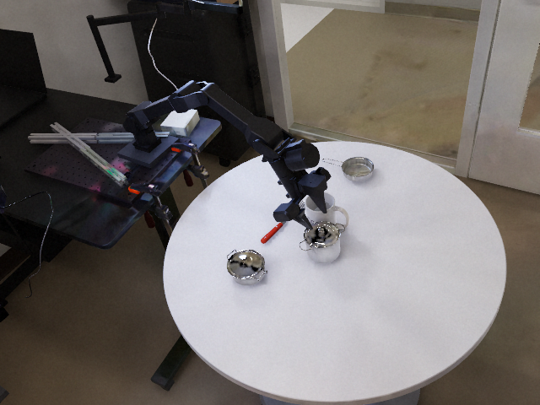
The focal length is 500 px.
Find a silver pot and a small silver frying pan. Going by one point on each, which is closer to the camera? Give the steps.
Silver pot: at (321, 253), depth ≈ 128.5 cm
Small silver frying pan: at (360, 173), depth ≈ 156.0 cm
Compare the depths: 128.5 < 156.0
Closer: silver pot
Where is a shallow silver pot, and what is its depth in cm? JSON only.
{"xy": [241, 282], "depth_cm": 128.2}
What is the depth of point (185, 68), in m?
2.511
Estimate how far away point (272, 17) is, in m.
2.550
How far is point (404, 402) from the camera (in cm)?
173.6
